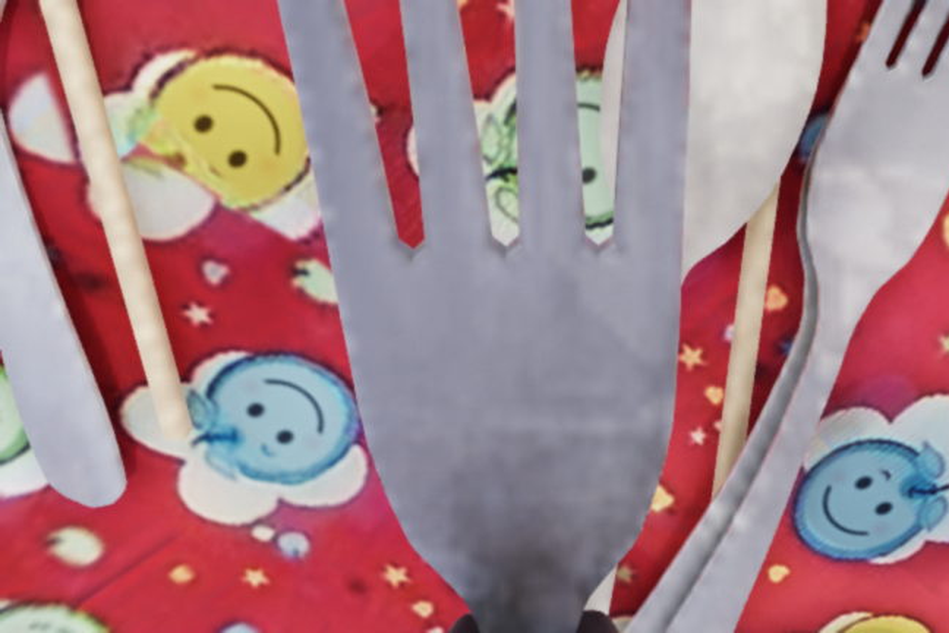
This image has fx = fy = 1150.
Question: Work out how much the end effector should move sideways and vertically to point at the grey fork at (873, 233). Use cm.
Answer: 5.4 right, 0.5 up

Question: Measured only along the gripper's pointing direction, how far away from the fingertips is the grey fork at (873, 233) in cm? Leave out the unit.
Answer: 8.8

